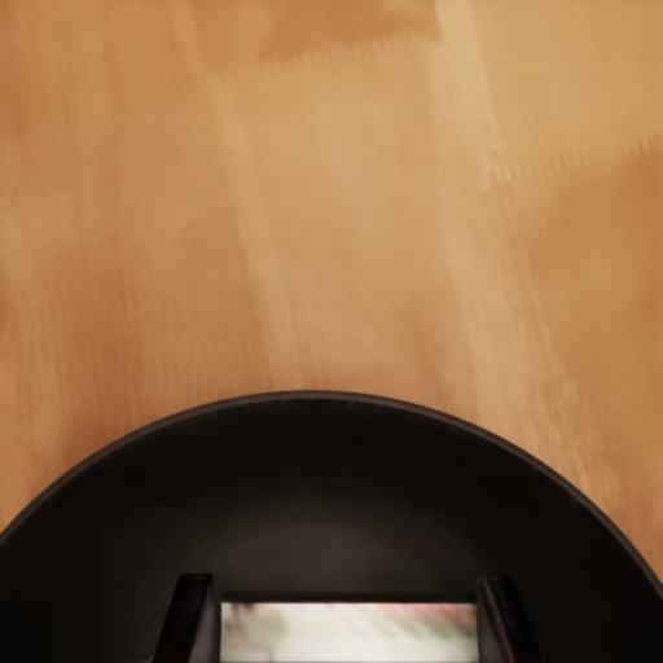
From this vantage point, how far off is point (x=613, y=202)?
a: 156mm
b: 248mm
b: 248mm
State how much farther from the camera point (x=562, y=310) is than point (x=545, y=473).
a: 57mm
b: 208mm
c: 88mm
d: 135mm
c: 88mm
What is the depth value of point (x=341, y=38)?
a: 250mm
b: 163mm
a: 250mm
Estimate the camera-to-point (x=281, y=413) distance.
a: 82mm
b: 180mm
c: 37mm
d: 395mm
b: 180mm
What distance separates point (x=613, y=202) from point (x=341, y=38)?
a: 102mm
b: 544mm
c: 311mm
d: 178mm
a: 102mm
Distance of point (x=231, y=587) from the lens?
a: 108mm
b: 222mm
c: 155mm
b: 222mm
